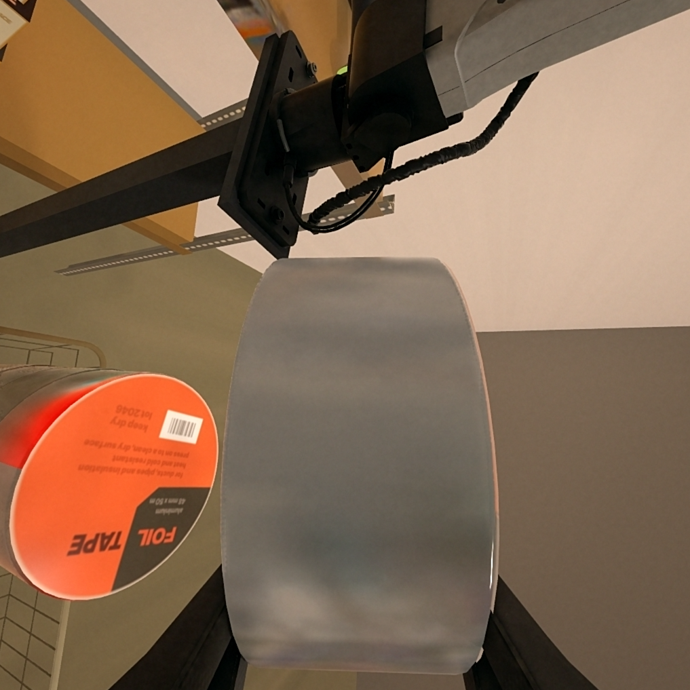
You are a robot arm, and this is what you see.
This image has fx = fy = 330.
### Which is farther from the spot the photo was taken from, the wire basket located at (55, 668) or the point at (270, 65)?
The wire basket located at (55, 668)

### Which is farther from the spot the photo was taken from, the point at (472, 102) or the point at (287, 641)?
The point at (472, 102)

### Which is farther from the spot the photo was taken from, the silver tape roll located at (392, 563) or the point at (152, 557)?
The point at (152, 557)

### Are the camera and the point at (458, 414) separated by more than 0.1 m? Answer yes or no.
No

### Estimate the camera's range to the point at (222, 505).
0.061 m

